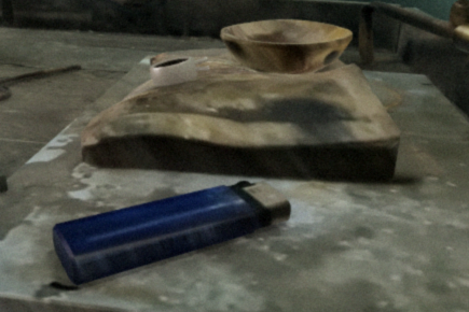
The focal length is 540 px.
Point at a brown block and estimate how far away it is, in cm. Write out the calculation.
Pixel: (257, 128)
Edge pixels: (116, 103), (394, 122)
Size in pixels = √((394 - 116)² + (122 - 103)²) = 279 px
Real size ≈ 12.7 cm
Distance from the camera = focal length · real size / size in pixels = 540 · 12.7 / 279 = 24.6 cm
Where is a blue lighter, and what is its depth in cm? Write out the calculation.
Pixel: (203, 213)
Edge pixels: (58, 256), (287, 199)
Size in pixels = √((287 - 58)² + (256 - 199)²) = 236 px
Real size ≈ 8.1 cm
Distance from the camera = focal length · real size / size in pixels = 540 · 8.1 / 236 = 18.5 cm
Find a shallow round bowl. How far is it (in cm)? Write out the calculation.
Pixel: (290, 57)
Edge pixels: (226, 46), (346, 46)
Size in pixels = 346 - 226 = 120 px
Real size ≈ 7.1 cm
Distance from the camera = focal length · real size / size in pixels = 540 · 7.1 / 120 = 31.9 cm
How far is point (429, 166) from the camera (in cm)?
25.9
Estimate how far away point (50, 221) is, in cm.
19.4
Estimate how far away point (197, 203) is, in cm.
18.9
